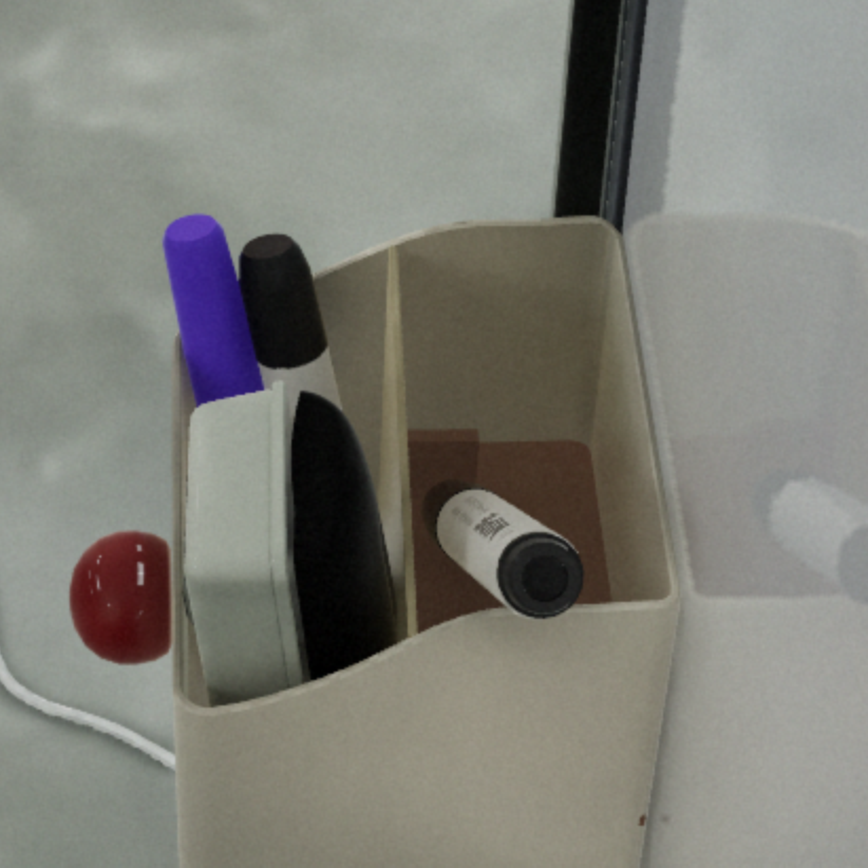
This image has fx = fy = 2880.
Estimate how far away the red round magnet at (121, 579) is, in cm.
64.5
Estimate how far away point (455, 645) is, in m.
0.581
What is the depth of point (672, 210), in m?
0.586
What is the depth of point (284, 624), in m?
0.577
